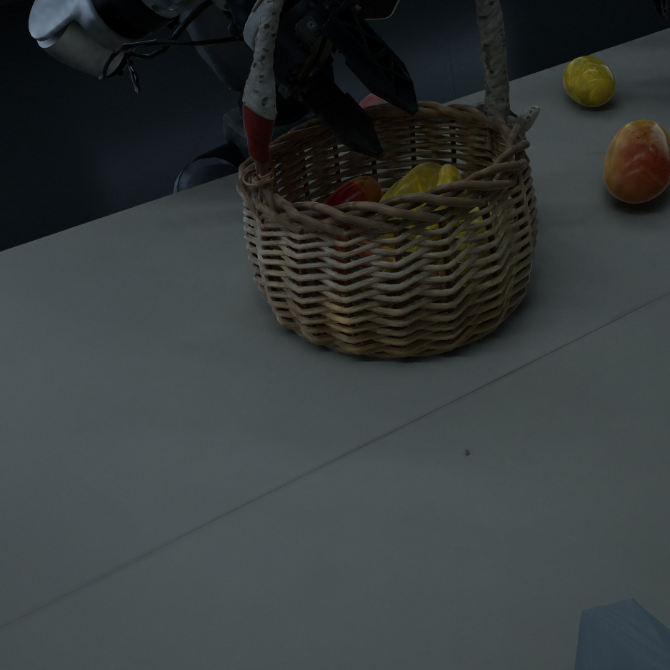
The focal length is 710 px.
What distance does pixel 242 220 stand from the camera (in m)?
0.659

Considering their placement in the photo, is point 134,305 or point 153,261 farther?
point 153,261

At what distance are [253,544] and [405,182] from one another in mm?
287

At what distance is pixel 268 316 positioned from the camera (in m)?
0.538

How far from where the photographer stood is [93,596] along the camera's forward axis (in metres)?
0.368

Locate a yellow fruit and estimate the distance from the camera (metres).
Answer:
(579, 73), 0.748 metres

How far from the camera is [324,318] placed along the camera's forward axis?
472mm

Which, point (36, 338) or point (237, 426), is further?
point (36, 338)

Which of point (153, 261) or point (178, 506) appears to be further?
point (153, 261)

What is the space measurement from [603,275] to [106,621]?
40.4 cm

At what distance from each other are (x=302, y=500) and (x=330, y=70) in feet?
4.967

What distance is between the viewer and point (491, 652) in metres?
0.321

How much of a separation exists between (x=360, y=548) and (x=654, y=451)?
0.174 m

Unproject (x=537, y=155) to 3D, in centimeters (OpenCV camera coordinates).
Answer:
(19.7, -17.5, 69.2)

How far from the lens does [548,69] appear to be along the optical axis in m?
0.864

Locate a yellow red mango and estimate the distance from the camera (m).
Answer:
(633, 156), 0.574 m

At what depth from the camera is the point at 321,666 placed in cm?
32.5

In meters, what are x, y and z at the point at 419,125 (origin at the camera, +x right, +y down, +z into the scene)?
(0.067, -0.167, 0.568)

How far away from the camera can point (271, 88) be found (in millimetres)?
418

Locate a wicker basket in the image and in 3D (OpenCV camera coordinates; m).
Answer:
(499, 133), at (0.119, -0.146, 0.514)
